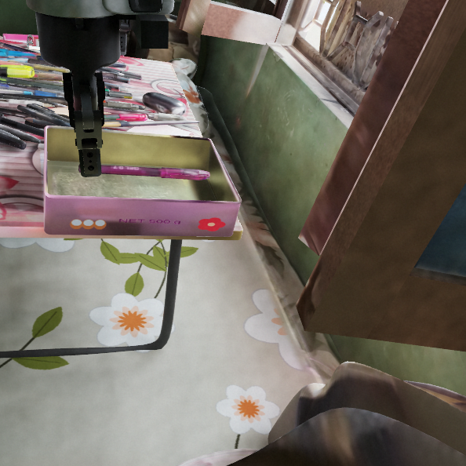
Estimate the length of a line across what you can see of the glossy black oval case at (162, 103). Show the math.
Physical size ≈ 7.5 cm
Edge pixels: (142, 97), (185, 111)
Size in the image = √((185 − 142)² + (111 − 97)²) = 45 px
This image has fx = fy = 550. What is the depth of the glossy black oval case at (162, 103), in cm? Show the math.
Distance = focal length × physical size ÷ size in the image = 550 × 7.5 ÷ 45 = 91.7 cm
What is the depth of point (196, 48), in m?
1.817
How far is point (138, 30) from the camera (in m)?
0.511
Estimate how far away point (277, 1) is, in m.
1.430
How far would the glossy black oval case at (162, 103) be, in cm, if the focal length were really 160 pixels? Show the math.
Distance = focal length × physical size ÷ size in the image = 160 × 7.5 ÷ 45 = 26.7 cm
